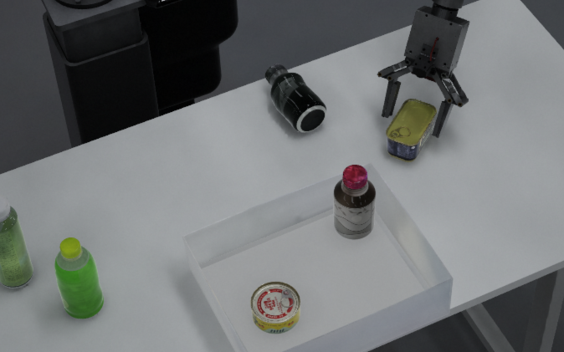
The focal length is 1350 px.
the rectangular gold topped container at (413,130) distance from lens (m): 2.2
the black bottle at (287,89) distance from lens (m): 2.3
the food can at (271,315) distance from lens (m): 2.0
